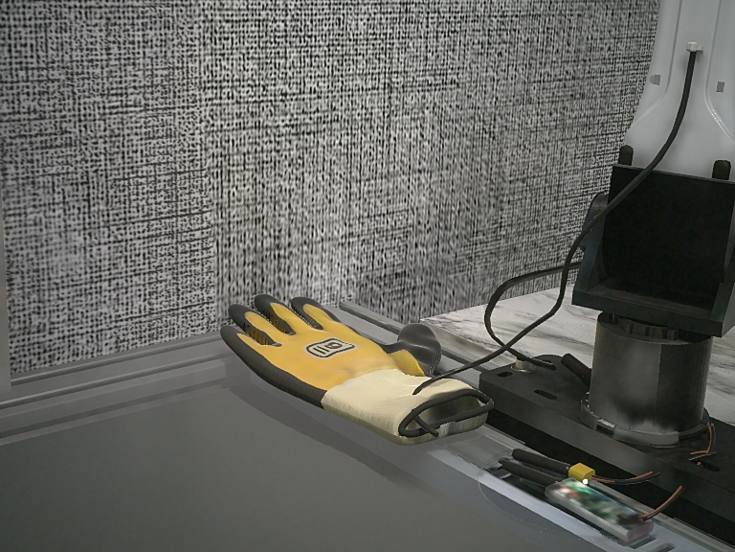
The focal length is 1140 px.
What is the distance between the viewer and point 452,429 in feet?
2.125

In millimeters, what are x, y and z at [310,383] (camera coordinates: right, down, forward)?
(-34, 65, 687)

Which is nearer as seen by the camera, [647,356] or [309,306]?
[647,356]

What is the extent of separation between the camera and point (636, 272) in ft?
2.005

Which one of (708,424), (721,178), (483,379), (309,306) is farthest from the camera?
(309,306)

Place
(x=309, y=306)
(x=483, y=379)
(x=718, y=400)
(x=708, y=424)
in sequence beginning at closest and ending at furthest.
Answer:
1. (x=708, y=424)
2. (x=483, y=379)
3. (x=718, y=400)
4. (x=309, y=306)

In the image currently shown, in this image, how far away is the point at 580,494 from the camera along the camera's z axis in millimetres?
588

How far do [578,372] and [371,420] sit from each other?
0.414 feet

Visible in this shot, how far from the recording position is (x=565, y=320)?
0.880 metres

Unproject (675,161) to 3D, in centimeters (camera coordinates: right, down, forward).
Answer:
(15.9, -5.9, 58.8)

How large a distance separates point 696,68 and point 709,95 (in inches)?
0.60

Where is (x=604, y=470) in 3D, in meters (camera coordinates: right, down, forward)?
(0.130, 0.106, 0.621)

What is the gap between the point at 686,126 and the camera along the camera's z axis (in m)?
0.583

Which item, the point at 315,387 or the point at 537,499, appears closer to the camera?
the point at 537,499

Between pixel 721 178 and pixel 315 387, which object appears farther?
pixel 315 387

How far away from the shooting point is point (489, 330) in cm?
70.0

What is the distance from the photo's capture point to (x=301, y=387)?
0.690m

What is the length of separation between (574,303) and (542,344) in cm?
20.9

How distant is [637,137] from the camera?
597 mm

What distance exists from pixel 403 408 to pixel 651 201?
17.7 centimetres

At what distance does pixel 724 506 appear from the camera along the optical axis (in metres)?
0.558

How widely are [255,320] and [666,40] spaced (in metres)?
0.338

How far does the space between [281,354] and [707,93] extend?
308 mm
